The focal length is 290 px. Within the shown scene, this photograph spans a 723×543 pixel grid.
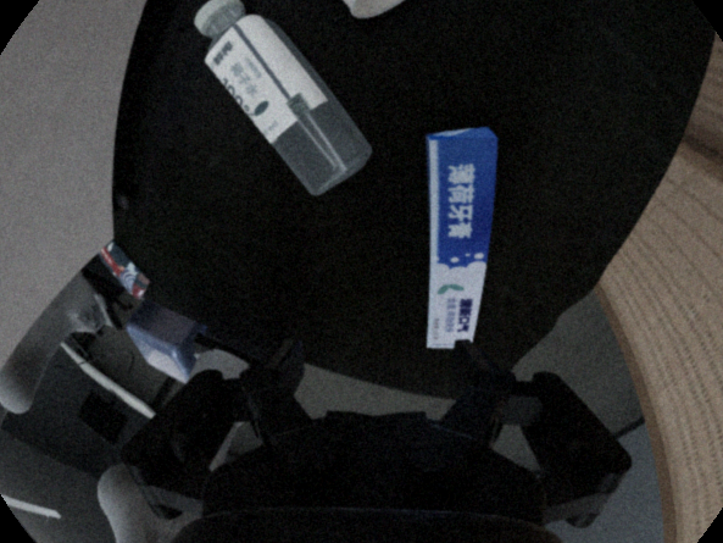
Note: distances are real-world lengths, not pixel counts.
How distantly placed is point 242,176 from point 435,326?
25.4 cm

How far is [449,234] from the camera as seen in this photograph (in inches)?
8.91

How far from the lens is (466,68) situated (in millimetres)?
173

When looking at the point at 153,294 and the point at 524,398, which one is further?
the point at 153,294

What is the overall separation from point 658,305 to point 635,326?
3.55 inches

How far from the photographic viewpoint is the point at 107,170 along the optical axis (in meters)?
0.232

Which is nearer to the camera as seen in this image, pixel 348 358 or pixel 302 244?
pixel 302 244

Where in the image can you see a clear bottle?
[273, 86]

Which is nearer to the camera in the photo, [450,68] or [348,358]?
[450,68]

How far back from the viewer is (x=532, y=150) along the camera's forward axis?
0.652 ft

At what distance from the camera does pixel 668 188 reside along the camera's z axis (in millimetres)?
376

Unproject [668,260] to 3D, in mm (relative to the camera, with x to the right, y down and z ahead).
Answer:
(659, -26, 382)

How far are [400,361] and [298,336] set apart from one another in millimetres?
158

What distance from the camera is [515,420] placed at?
0.092 meters

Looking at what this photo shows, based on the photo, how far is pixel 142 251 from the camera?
0.393 metres

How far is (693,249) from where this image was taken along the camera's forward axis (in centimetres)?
30.7

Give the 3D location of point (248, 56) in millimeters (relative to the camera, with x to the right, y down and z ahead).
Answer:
(-77, -144, 150)

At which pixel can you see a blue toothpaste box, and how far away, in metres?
(455, 261), 0.241 metres

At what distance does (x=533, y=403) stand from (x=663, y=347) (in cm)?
63.6
